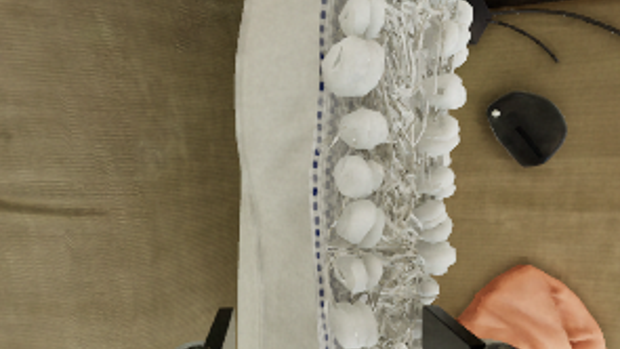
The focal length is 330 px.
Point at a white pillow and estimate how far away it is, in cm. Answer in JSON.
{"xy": [337, 76], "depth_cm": 10.7}
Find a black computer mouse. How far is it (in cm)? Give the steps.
Location: (539, 127)
Endpoints: (502, 94), (554, 155)
Apparent size = √((554 − 502)² + (155 − 94)²) = 80 px
True size ≈ 9.9 cm
Depth = focal length × true size ÷ apparent size = 330 × 9.9 ÷ 80 = 40.8 cm
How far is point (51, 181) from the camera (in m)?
0.28
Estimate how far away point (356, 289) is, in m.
0.12
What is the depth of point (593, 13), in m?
0.40
